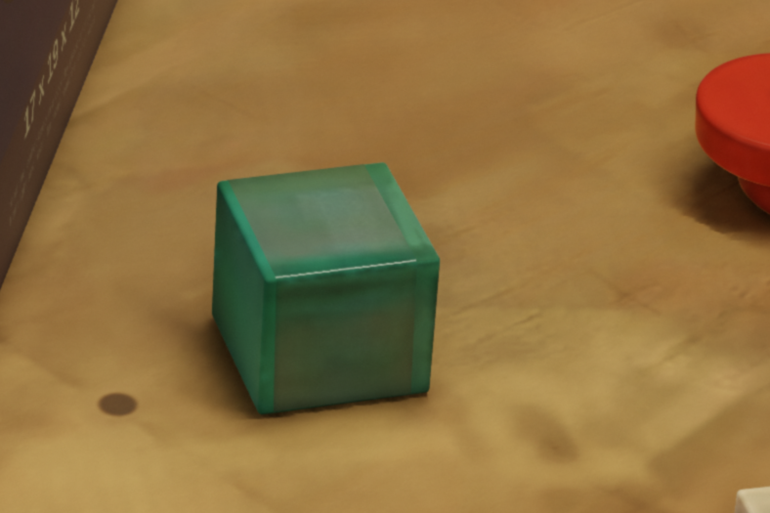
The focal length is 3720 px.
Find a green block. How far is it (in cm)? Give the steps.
Location: (349, 271)
Edge pixels: (312, 170), (339, 404)
Span in the image = sqrt((339 - 312)^2 + (404 - 170)^2) = 236 px
True span ≈ 4.4 cm
Depth = focal length * true span / span in the image = 3720 * 4.4 / 236 = 69.4 cm
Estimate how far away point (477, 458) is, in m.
0.659
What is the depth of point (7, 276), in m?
0.699
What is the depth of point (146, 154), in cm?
73.6
